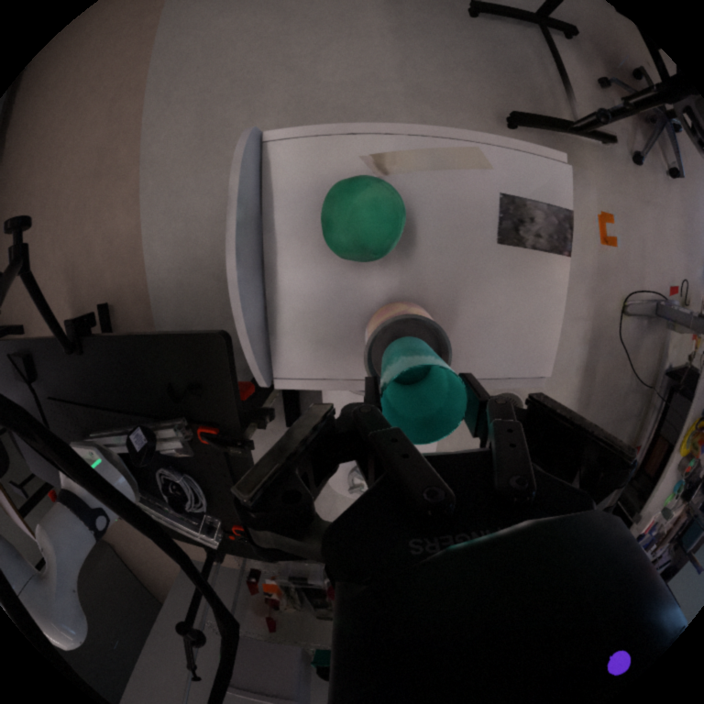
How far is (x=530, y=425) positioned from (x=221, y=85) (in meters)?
1.458

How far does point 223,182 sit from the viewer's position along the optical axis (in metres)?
0.952

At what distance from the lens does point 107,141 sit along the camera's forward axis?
33.67 inches

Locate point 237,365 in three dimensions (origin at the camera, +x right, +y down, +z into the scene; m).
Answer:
(-0.483, 0.056, 1.202)

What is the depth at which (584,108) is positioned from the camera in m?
0.715

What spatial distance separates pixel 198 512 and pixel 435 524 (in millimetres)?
683

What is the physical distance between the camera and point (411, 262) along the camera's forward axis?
0.810ft

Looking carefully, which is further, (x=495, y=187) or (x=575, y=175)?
(x=575, y=175)

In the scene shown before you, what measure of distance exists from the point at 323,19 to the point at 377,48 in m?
0.295

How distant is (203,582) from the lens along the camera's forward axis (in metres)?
0.070

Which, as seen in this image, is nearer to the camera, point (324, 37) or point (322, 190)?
point (322, 190)

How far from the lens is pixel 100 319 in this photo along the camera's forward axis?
1.108m

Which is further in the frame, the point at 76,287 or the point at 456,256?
the point at 76,287

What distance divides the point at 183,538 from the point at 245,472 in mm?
407

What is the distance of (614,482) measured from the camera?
6.7 centimetres

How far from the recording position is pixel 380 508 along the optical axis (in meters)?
0.074

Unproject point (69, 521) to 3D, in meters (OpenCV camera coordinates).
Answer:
(-0.498, 0.298, 0.294)

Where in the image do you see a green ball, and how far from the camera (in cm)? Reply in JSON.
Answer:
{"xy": [359, 207], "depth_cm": 17.8}
